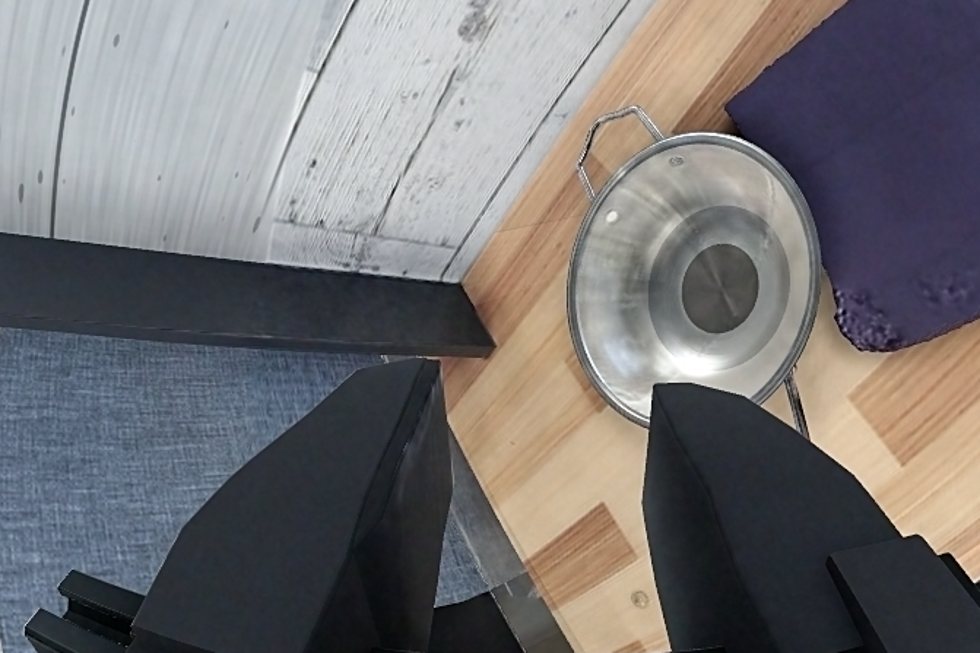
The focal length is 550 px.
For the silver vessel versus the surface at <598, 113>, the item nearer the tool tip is the silver vessel.
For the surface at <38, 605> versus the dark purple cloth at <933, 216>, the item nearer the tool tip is the dark purple cloth.
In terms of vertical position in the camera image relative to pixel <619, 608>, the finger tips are further up.
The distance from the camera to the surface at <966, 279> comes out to 12.8 centimetres.
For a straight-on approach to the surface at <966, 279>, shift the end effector 12.1 centimetres to the right and 0.7 centimetres up.
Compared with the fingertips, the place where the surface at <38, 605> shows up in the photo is lower.
